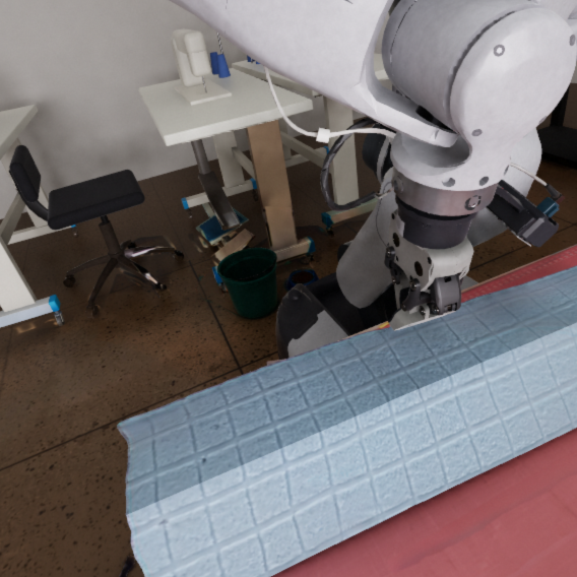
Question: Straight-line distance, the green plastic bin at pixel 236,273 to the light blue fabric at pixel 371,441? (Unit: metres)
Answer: About 1.56 meters.

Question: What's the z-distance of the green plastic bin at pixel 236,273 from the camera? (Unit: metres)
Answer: About 1.90 meters.

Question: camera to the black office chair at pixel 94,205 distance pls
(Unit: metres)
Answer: About 1.82 meters.

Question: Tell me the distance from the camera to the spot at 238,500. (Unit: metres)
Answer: About 0.35 meters.

